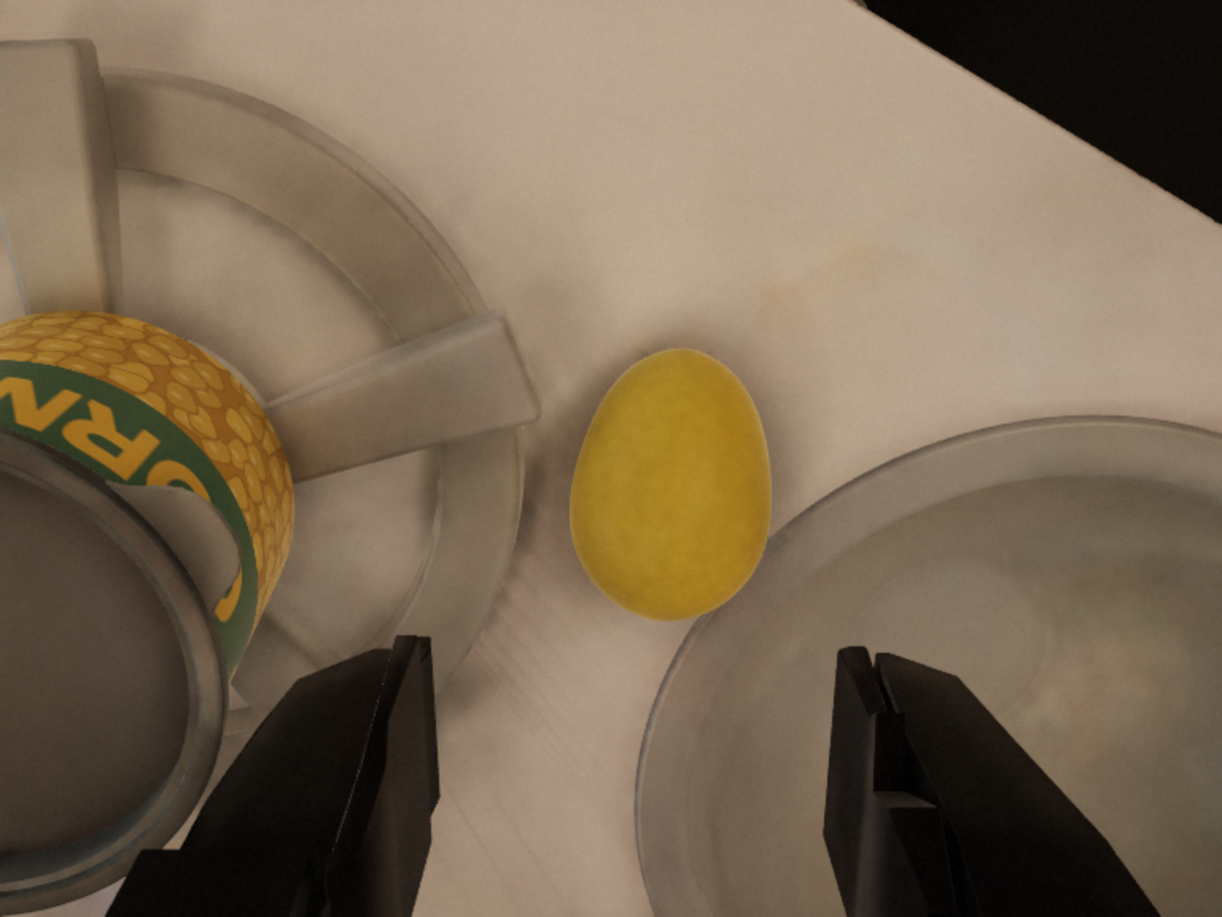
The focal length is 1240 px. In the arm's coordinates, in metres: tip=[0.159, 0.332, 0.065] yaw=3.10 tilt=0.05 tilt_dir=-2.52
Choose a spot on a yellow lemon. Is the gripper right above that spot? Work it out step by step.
Yellow lemon: pixel (656, 441)
Going straight down, the gripper lands at: (609, 525)
Offset right in the picture ≈ 0.007 m
Offset up in the picture ≈ 0.013 m
Picture right, in the arm's axes = (cos(yaw), sin(yaw)) = (cos(3.10), sin(3.10)) = (-0.999, 0.042)
Picture up, in the arm's axes = (-sin(yaw), cos(yaw)) = (-0.042, -0.999)
Move = offset right · picture right + offset up · picture up = 0.007 · (-0.999, 0.042) + 0.013 · (-0.042, -0.999) = (-0.008, -0.013) m
New position = tip + move = (0.159, 0.332) + (-0.008, -0.013) = (0.151, 0.319) m
Length of the move = √((-0.008)² + (-0.013)²) = 0.015 m
Lined up (within 0.02 m)? 0.015 < 0.02, so yes
